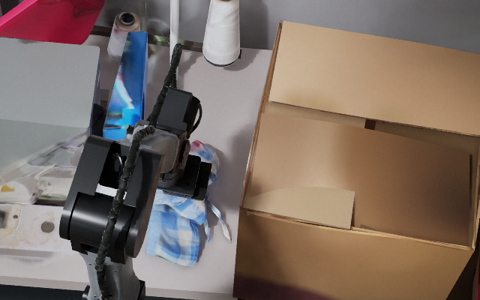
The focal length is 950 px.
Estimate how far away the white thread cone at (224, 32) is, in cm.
181.6
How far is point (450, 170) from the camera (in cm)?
141.3
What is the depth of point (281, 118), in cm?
142.5
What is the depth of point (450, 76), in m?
1.495
